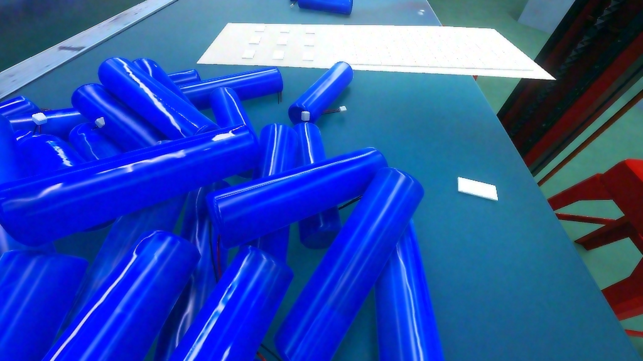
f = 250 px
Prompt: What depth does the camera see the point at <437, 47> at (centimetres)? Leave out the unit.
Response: 24.6

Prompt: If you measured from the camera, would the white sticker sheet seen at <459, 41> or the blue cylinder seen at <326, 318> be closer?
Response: blue cylinder

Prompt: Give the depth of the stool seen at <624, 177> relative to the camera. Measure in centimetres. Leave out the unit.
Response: 55.9

